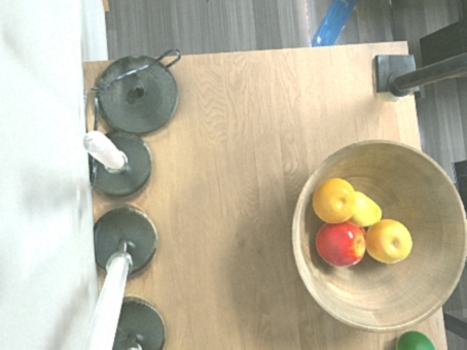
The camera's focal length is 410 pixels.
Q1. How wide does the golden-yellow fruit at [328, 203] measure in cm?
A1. 7.1

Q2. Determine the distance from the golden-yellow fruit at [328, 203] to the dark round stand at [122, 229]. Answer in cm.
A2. 35.6

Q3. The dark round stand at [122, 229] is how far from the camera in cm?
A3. 72.6

